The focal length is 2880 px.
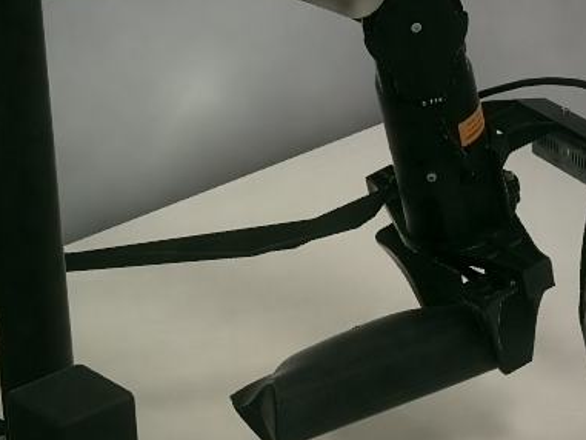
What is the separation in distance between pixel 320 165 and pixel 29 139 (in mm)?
953

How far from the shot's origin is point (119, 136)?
2072mm

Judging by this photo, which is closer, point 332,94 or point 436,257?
point 436,257

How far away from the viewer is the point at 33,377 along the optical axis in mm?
1278

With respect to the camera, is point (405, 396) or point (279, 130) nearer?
point (405, 396)

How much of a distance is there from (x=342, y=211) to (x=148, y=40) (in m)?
0.41

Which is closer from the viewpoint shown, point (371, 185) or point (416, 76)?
point (416, 76)

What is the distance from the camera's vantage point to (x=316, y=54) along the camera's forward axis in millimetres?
2174

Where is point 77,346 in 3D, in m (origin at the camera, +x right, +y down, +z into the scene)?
(-0.144, 0.085, 1.926)

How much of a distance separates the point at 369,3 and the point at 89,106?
2.713ft

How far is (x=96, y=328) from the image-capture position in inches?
76.74

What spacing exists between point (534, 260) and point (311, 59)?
0.56 meters

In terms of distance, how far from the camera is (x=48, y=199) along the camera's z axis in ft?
4.09

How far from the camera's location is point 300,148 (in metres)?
2.19

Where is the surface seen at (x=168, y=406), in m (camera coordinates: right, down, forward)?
(-0.080, 0.120, 1.845)

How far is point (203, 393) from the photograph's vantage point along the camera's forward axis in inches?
73.22

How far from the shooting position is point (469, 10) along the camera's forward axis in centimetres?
220.5
